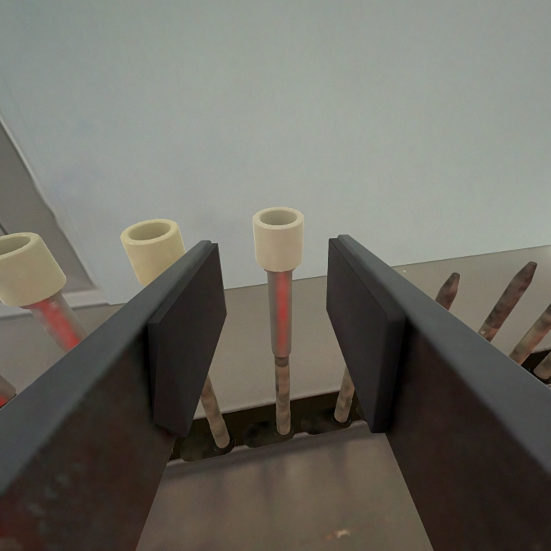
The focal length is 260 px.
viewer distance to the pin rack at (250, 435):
22 cm
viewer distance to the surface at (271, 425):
23 cm
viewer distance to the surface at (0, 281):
9 cm
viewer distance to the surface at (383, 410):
5 cm
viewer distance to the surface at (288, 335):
15 cm
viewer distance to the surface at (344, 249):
8 cm
